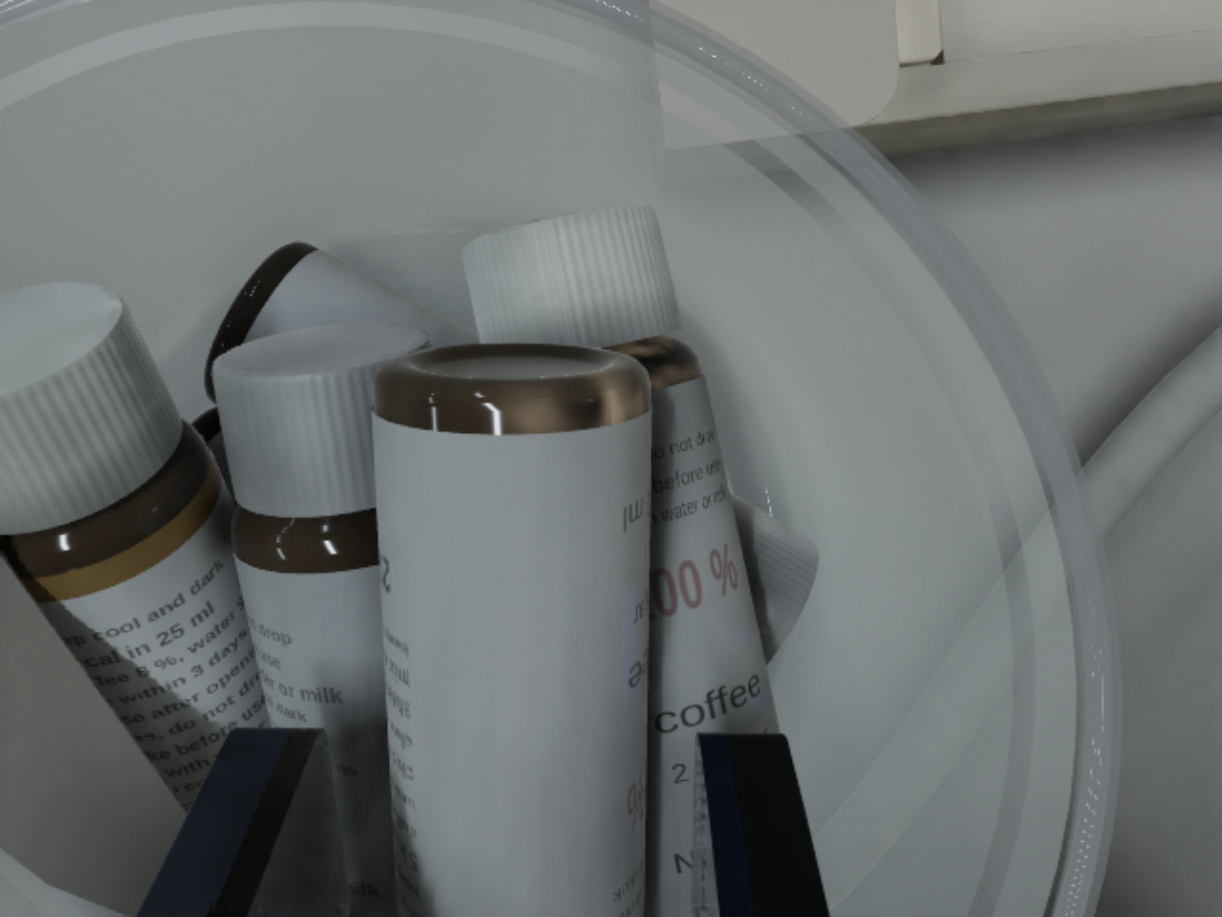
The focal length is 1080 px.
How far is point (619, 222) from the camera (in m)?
0.106
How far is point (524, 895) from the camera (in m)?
0.092
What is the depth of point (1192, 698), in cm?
16.1
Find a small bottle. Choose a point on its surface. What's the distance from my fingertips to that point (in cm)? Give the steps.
Where the fingertips would meet: pixel (518, 818), depth ≈ 9.4 cm
Small bottle: pixel (545, 428), depth ≈ 8.2 cm
Ahead = object depth - fingertip depth = 8.2 - 9.4 = -1.2 cm
Right of the fingertips ≈ 0.3 cm
Down from the fingertips ≈ -3.3 cm
Straight-line distance = √(ahead² + right² + down²) = √((-1.2)² + 0.3² + (-3.3)²) = 3.5 cm
